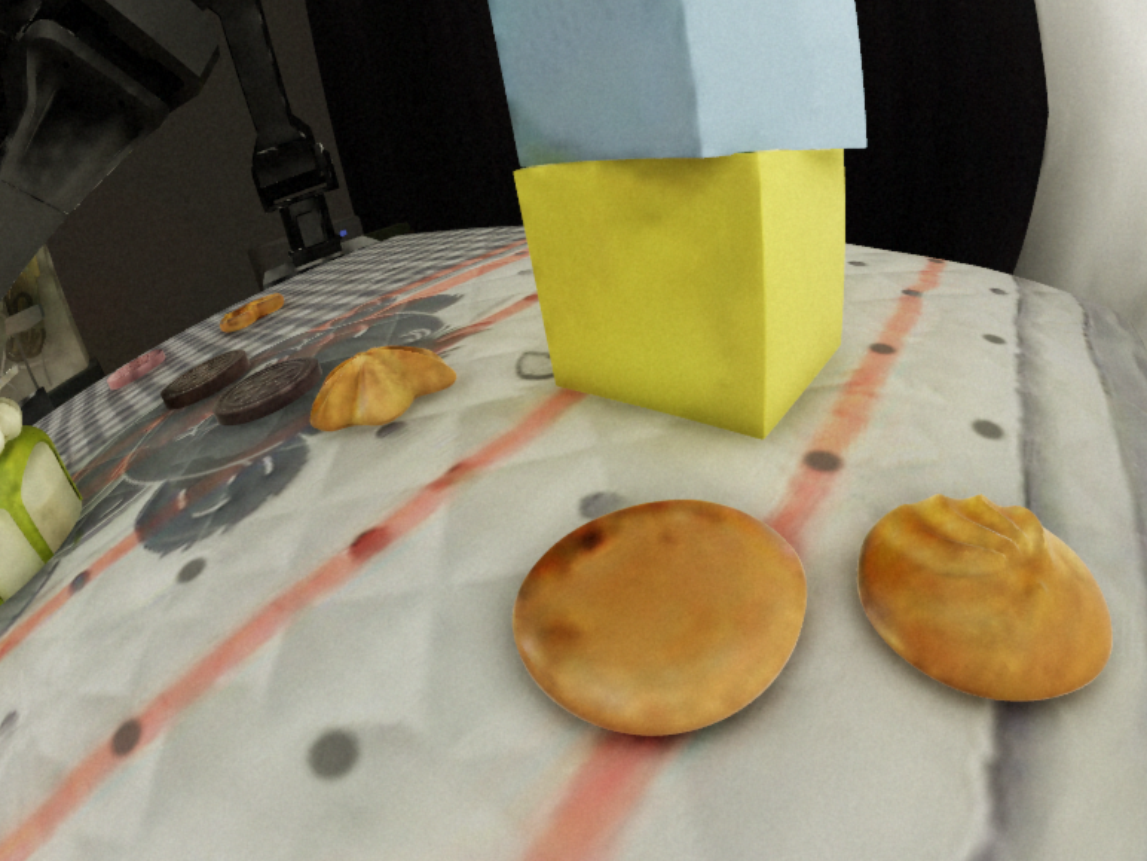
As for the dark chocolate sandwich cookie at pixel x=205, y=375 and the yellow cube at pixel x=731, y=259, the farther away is the dark chocolate sandwich cookie.
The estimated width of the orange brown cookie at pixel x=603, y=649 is 4 centimeters.
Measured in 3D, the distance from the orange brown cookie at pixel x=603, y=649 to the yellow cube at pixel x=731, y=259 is 7 centimeters.
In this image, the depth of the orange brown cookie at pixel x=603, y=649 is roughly 7 centimeters.
